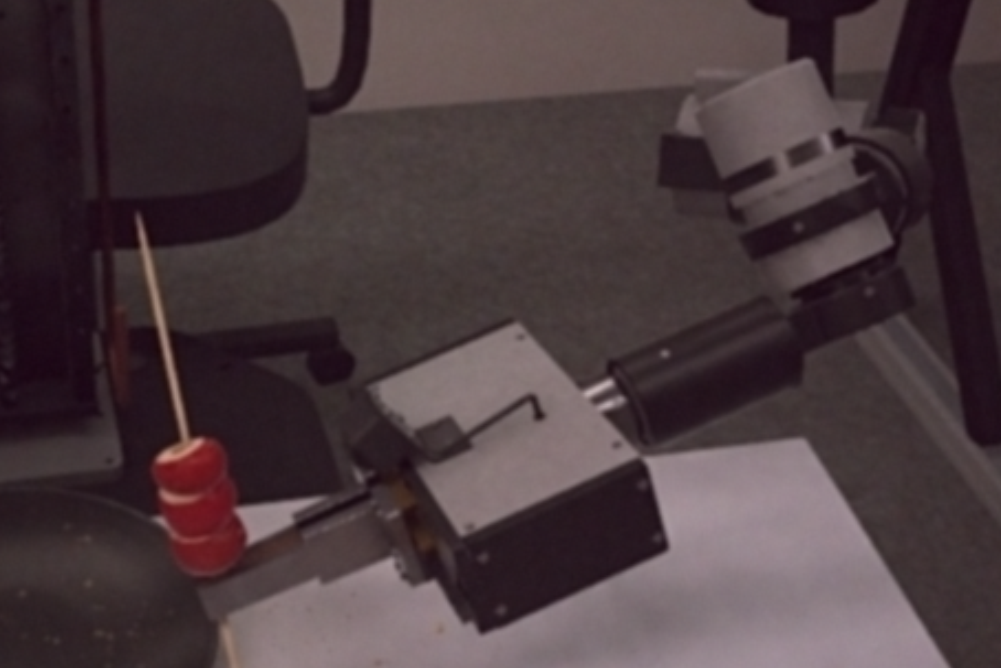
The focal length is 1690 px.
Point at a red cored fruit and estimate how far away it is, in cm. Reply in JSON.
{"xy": [179, 479], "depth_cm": 65.2}
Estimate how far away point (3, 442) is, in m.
1.405
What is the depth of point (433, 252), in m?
2.274
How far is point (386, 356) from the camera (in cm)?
208.9
